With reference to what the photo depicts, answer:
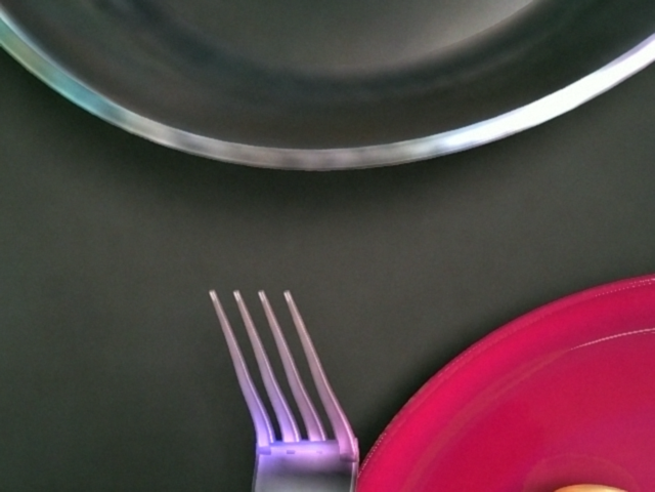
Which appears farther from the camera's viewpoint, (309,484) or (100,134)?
(100,134)

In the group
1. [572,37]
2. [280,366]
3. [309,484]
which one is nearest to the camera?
[309,484]

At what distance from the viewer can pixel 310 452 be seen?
0.154 meters

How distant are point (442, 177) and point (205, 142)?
2.61 inches

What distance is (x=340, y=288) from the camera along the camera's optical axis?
193mm

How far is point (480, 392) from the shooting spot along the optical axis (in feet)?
0.584

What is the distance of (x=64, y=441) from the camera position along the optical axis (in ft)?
0.681

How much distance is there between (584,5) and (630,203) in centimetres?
5.1

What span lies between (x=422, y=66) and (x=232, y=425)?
11.1cm

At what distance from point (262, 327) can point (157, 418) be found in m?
0.041

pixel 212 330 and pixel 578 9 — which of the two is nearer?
pixel 578 9

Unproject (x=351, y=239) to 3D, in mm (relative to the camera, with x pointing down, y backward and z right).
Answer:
(-2, -193, 7)

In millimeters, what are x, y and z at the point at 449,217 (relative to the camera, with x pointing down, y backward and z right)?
(-8, -188, 33)

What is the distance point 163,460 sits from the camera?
7.92 inches

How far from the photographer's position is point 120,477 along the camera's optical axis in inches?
8.02

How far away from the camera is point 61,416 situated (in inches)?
8.19

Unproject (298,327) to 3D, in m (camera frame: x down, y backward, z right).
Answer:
(0.017, -0.148, -0.006)

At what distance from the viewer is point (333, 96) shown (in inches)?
7.46

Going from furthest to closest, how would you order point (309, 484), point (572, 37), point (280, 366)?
point (280, 366), point (572, 37), point (309, 484)

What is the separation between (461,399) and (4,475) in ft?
0.454

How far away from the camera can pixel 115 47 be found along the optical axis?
193 millimetres

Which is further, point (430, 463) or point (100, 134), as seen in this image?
point (100, 134)

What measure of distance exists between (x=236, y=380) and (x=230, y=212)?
0.047 m
